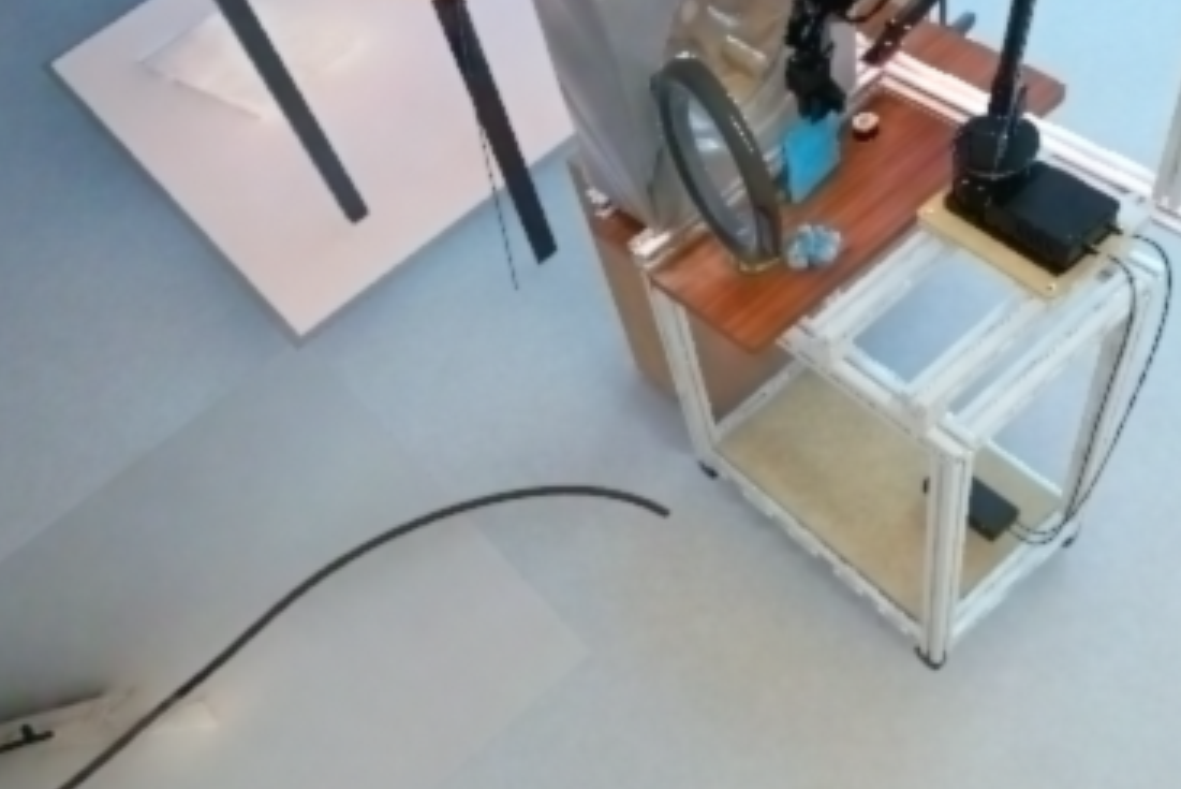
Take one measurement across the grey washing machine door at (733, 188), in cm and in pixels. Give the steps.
True size ≈ 23.7 cm
Endpoints: (667, 61), (770, 260)
Apparent size = sqrt((770 - 667)^2 + (260 - 61)^2) = 224 px
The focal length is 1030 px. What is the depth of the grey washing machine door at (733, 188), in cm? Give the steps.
Depth = focal length * true size / apparent size = 1030 * 23.7 / 224 = 109.0 cm
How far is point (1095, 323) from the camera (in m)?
1.259
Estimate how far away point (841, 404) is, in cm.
198.6
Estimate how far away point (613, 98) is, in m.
1.229
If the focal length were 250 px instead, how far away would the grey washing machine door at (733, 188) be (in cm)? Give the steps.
Depth = focal length * true size / apparent size = 250 * 23.7 / 224 = 26.5 cm
